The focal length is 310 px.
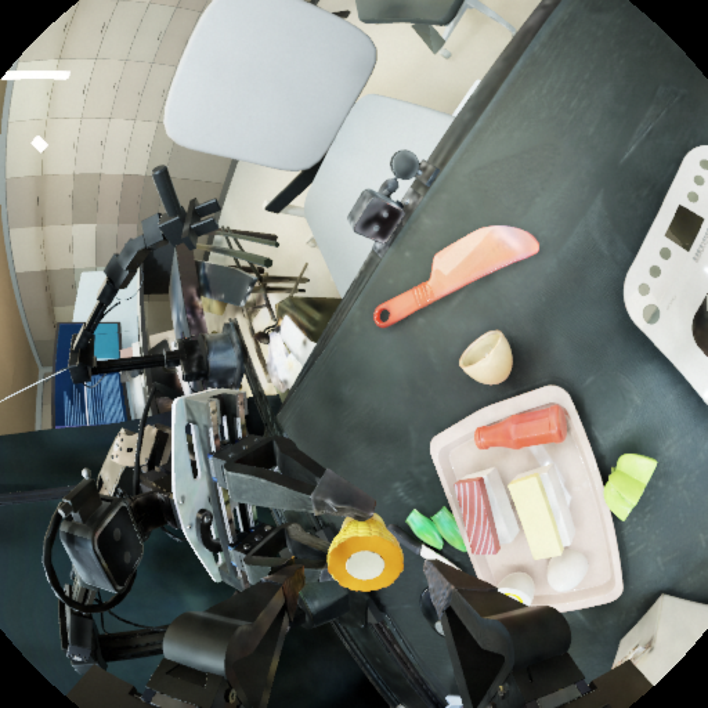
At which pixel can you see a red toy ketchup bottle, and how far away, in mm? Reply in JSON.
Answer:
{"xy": [520, 437], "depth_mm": 202}

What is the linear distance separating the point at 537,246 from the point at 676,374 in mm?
147

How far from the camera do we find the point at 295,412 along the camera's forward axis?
20.13 inches

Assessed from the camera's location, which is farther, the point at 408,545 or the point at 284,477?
the point at 408,545

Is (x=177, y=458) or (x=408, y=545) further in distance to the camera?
(x=408, y=545)

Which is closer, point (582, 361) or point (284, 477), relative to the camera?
point (284, 477)

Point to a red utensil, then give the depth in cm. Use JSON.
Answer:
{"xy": [473, 256], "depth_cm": 24.8}

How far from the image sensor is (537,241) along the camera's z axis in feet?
0.669

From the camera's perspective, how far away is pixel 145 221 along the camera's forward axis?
1.222ft

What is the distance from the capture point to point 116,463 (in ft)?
0.681

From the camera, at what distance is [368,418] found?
0.374 m

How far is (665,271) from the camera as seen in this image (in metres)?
0.114

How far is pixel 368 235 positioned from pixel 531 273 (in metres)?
0.166

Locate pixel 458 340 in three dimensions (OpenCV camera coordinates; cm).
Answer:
(9.6, -1.2, 27.3)

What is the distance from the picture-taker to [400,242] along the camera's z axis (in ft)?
1.030

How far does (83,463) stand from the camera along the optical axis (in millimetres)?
480

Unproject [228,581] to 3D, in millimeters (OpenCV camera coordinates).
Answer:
(-94, 171, 174)

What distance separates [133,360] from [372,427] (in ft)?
1.702

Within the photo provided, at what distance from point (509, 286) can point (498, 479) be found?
16.7 cm
